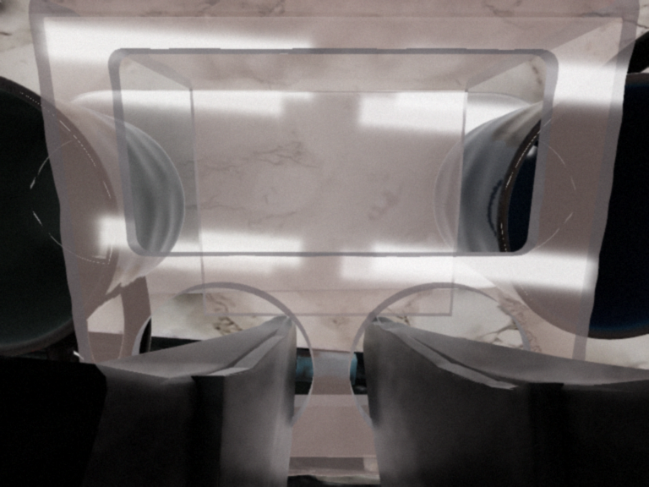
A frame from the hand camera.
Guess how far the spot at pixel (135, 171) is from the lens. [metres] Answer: approx. 0.147 m
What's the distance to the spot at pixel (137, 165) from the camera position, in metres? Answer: approx. 0.151 m
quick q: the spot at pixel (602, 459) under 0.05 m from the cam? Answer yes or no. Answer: yes
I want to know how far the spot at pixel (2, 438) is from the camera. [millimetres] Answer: approx. 25 mm
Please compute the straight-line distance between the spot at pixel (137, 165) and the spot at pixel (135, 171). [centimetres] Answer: approx. 0.5 cm
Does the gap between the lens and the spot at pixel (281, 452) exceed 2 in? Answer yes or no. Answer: yes
